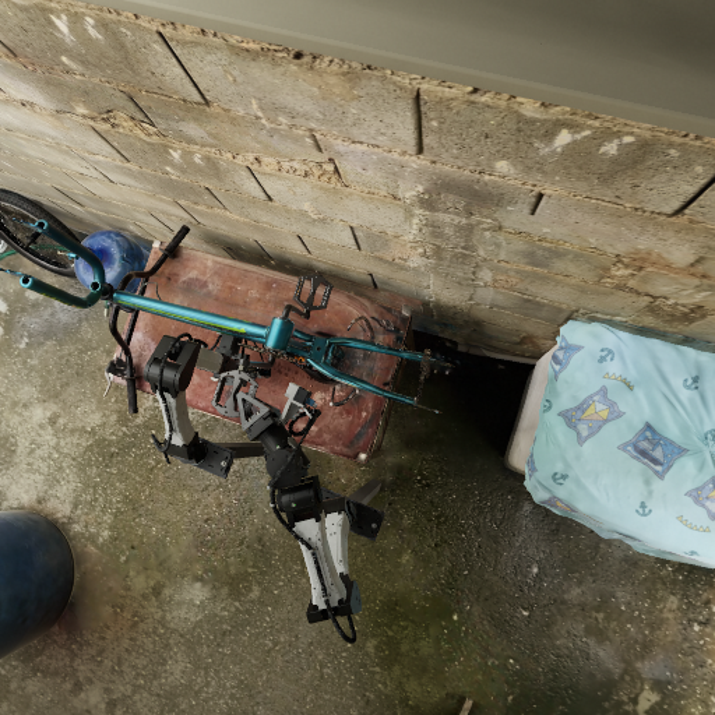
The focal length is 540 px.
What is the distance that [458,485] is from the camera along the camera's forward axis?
7.701 ft

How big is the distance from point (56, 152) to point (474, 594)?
2.223m

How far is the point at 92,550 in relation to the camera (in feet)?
8.284

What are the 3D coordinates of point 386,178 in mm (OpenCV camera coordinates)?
(56, -350, 1052)

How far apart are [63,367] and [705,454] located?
2702mm

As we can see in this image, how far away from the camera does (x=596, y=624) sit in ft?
7.184

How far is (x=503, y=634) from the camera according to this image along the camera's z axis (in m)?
2.234

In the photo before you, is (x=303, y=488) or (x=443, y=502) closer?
(x=303, y=488)

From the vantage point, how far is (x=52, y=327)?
8.958 feet

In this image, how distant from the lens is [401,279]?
174.6 cm

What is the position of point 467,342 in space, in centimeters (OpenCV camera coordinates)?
(48.3, -6.5, 237.2)

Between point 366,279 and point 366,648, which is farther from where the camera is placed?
point 366,648

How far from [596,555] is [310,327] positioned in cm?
153.5

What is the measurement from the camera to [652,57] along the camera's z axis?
2.066ft

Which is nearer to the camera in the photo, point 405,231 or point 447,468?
point 405,231

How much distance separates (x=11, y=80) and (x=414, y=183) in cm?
92.4

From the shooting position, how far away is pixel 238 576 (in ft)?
7.923
